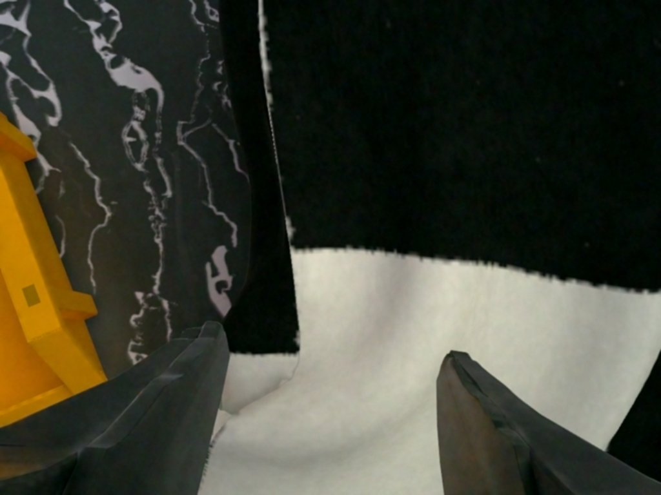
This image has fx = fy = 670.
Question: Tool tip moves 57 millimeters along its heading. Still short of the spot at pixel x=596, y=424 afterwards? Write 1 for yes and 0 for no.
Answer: 0

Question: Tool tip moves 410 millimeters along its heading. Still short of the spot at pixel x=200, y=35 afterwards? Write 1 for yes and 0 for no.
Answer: 0

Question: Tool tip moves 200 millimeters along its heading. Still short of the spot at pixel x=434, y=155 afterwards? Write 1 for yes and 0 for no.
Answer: 0

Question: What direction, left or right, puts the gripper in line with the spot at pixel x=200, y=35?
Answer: Left.

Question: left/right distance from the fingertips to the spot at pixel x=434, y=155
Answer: Right by 27 millimeters.

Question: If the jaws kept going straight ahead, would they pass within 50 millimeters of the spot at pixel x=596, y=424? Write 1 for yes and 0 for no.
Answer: 0

